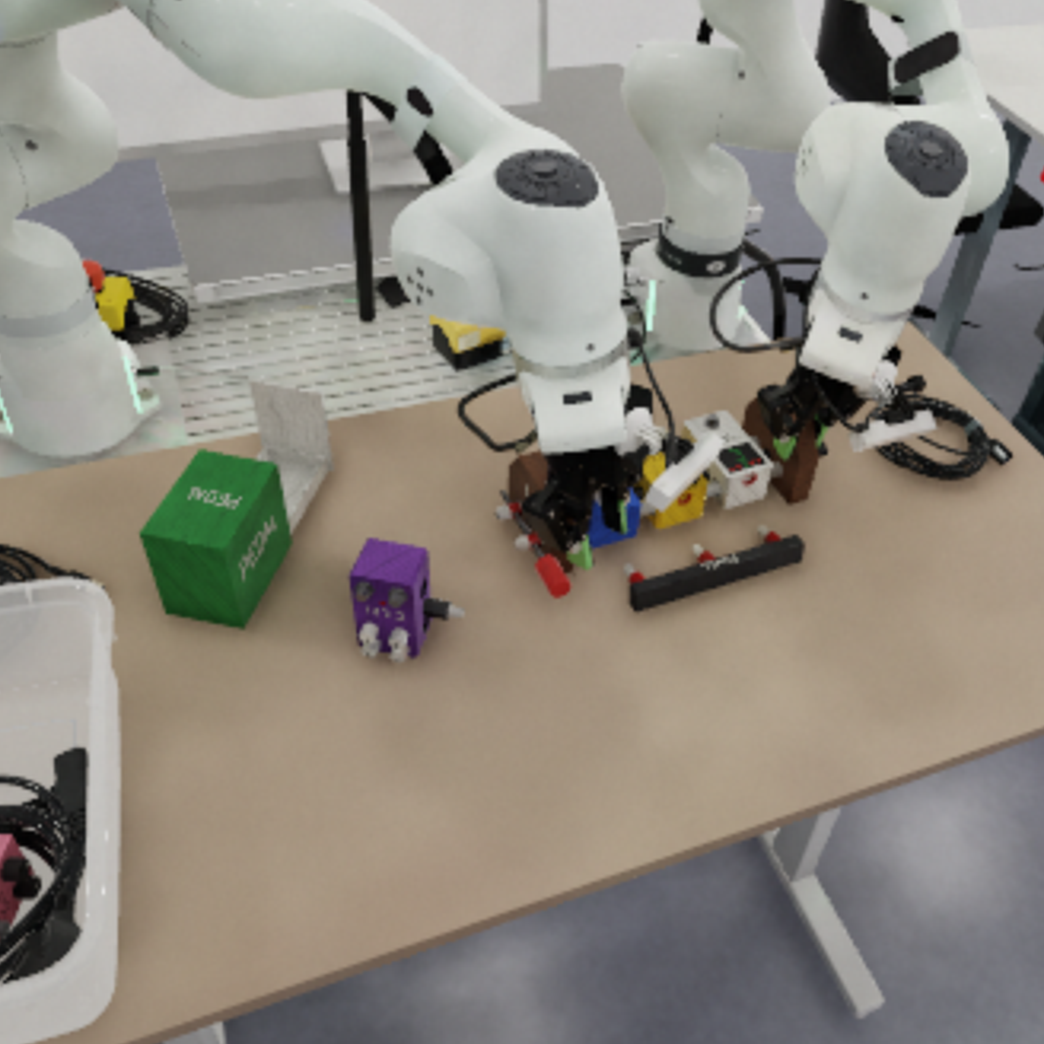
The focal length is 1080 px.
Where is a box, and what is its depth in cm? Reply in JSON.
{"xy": [246, 501], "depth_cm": 92.1}
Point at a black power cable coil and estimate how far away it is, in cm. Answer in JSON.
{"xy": [71, 778], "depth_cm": 76.3}
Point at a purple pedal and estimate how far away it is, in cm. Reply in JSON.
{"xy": [377, 574], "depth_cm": 88.3}
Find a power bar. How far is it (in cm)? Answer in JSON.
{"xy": [730, 564], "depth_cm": 102.4}
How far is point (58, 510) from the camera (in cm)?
103.3
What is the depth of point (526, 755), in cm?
88.6
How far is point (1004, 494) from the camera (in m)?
1.173
